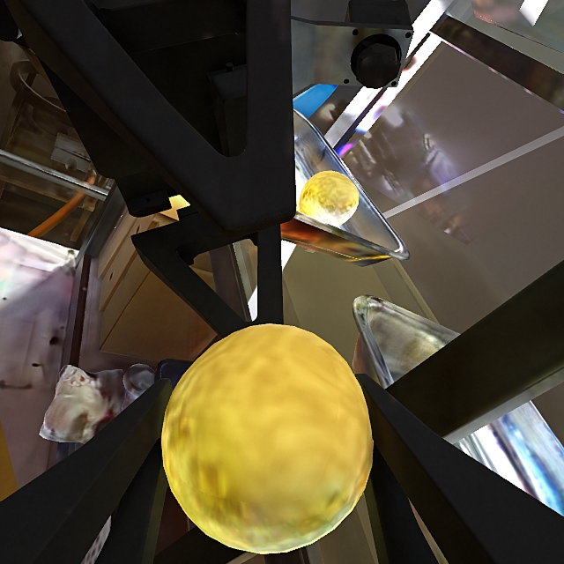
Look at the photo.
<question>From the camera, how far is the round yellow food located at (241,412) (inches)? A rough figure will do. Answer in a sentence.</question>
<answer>That's 3 inches.</answer>
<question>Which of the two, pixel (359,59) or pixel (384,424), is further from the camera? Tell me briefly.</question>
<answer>Farther: pixel (359,59)</answer>
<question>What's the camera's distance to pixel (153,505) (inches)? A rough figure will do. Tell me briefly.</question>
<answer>4 inches.</answer>
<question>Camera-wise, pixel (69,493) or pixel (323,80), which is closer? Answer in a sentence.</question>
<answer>It looks like pixel (69,493) is nearer.</answer>
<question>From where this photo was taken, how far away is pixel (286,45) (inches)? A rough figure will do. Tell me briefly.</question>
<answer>About 3 inches from the camera.</answer>
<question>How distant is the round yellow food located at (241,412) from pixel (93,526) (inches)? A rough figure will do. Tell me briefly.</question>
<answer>Roughly 1 inch in a straight line.</answer>
